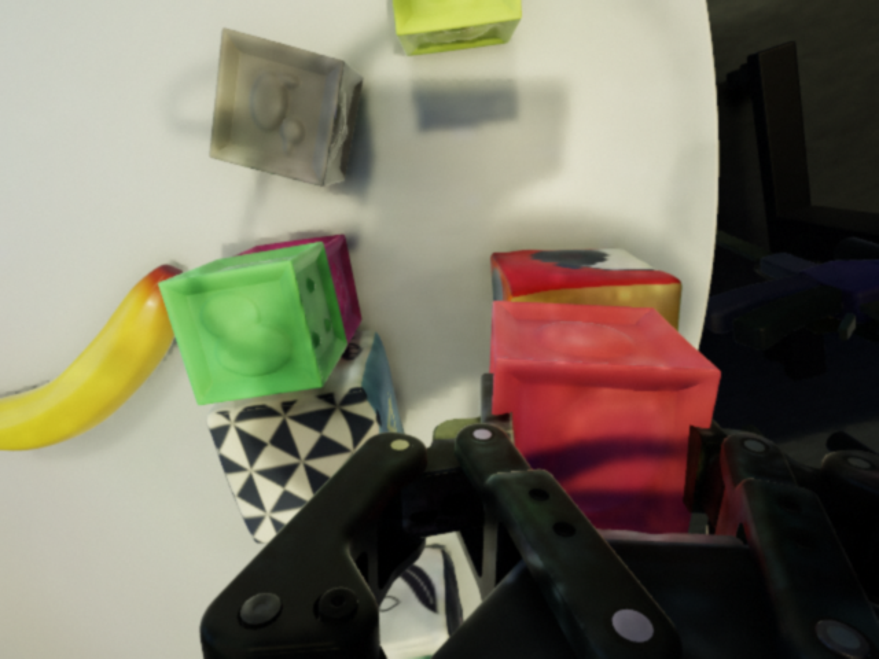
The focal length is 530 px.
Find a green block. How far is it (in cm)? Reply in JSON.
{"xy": [272, 346], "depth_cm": 21.5}
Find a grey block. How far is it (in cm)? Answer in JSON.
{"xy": [305, 107], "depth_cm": 23.9}
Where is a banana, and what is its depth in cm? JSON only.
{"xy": [85, 383], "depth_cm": 29.6}
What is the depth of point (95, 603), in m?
0.40
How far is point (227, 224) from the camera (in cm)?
30.6
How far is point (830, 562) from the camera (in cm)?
7.7
